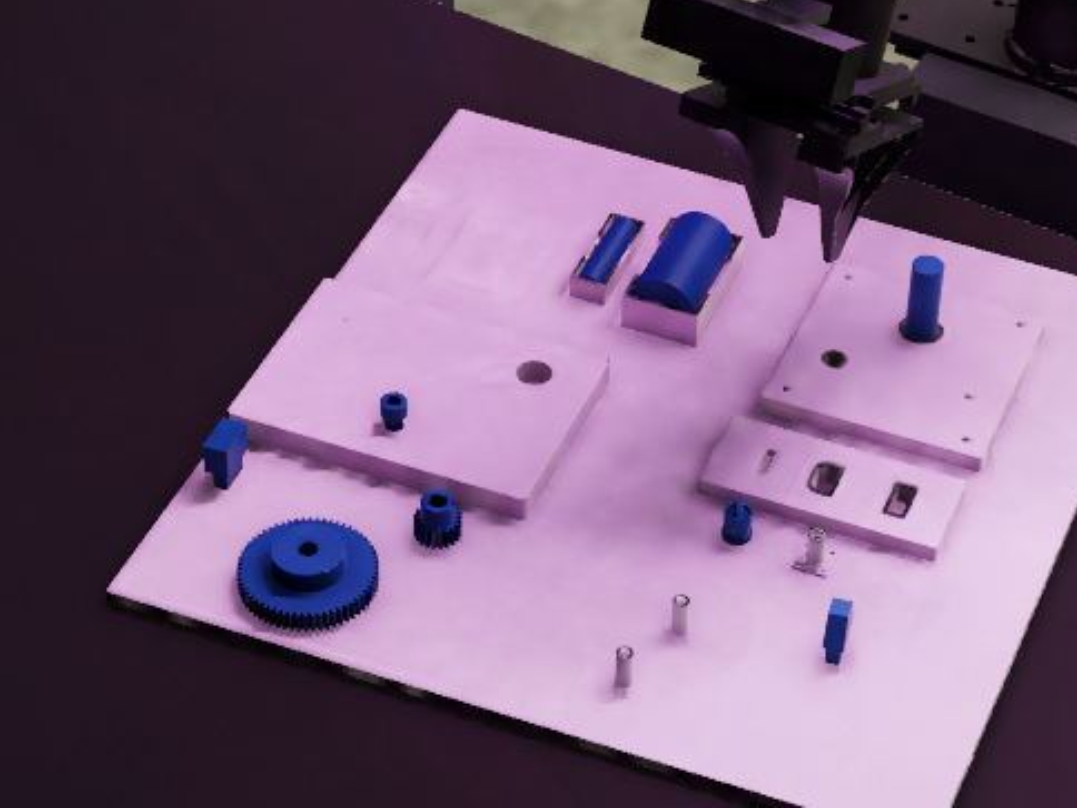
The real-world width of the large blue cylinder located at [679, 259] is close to 0.03m.
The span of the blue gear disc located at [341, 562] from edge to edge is 0.06m.
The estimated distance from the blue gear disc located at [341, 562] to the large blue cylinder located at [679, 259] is 0.25m.
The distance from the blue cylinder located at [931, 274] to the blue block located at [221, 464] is 0.35m.
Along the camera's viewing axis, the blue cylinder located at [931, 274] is 1.61m out.
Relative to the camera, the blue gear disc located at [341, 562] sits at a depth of 1.48m.
